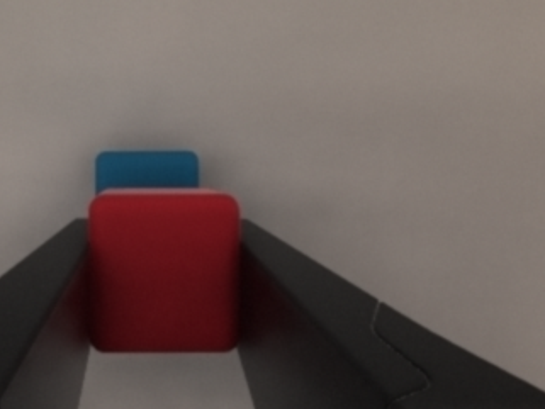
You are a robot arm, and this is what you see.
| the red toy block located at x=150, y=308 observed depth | 74 millimetres |
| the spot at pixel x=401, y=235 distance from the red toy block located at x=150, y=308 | 104 millimetres |
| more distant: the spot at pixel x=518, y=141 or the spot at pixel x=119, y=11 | the spot at pixel x=518, y=141 |
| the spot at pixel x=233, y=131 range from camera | 146 millimetres |
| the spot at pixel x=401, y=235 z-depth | 162 millimetres |
